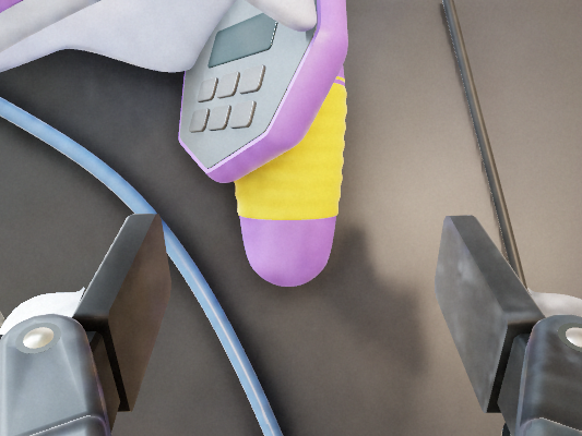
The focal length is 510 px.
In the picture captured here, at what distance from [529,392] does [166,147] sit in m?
0.14

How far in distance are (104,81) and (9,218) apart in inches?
2.25

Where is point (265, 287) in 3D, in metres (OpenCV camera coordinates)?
(-0.008, 0.023, 0.172)

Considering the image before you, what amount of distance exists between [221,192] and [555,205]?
11.3 cm

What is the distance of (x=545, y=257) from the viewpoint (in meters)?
0.17

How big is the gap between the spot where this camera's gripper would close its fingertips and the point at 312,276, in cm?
3.3

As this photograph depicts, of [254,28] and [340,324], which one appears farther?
[340,324]

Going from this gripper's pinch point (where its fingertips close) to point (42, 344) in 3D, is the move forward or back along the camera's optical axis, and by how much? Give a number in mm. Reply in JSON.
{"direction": "back", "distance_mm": 52}

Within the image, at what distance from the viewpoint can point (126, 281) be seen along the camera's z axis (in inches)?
3.53

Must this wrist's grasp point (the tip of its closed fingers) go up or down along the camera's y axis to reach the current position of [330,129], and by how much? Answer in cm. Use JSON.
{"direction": "up", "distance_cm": 3.0}

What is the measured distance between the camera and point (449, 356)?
0.17 meters

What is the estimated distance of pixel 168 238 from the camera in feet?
0.55

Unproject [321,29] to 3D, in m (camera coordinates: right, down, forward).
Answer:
(0.007, -0.042, 0.114)

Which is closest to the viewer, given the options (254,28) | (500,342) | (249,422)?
(500,342)

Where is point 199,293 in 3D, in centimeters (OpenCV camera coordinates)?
(-3.0, 2.5, 16.6)

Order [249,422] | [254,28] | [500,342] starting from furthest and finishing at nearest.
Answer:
[249,422] > [254,28] > [500,342]

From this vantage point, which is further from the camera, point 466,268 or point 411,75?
point 411,75

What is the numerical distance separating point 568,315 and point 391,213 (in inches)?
3.86

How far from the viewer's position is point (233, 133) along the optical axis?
5.23 inches

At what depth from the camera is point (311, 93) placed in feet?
0.39

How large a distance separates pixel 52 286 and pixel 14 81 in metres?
0.07

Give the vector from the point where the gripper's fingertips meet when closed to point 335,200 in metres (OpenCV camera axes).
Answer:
(0.010, -0.011, 0.027)

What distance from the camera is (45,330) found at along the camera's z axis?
73 millimetres

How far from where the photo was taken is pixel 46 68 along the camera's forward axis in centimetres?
17.8

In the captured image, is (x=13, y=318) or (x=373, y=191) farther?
(x=373, y=191)

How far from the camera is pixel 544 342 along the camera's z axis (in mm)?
71

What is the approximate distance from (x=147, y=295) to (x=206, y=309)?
65 millimetres
